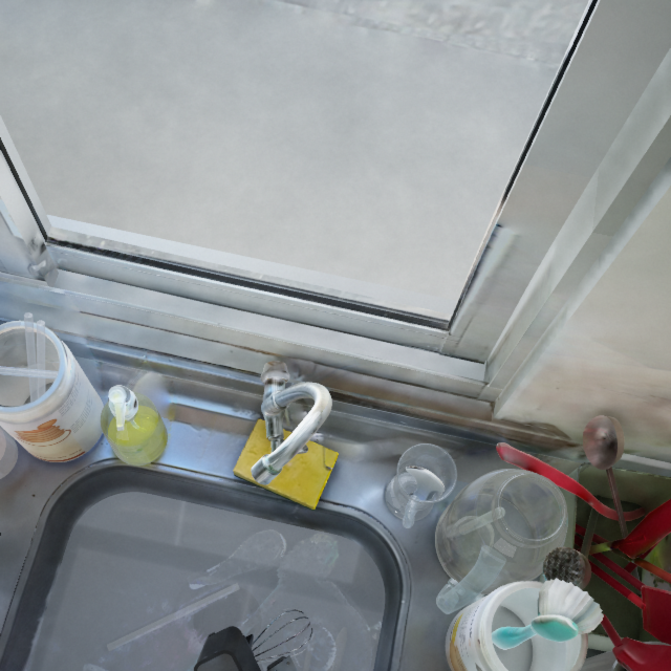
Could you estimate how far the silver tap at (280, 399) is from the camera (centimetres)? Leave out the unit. 97.6
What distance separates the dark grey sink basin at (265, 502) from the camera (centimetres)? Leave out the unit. 106.6
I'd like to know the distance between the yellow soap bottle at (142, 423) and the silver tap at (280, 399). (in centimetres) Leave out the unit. 15.1
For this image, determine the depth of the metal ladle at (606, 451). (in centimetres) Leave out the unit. 95.9
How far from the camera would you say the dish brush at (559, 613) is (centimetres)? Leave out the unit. 77.9
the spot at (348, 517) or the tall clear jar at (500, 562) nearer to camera tall clear jar at (500, 562)
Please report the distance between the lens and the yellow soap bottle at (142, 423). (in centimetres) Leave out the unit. 97.3
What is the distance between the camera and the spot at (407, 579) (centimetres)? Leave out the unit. 102.9
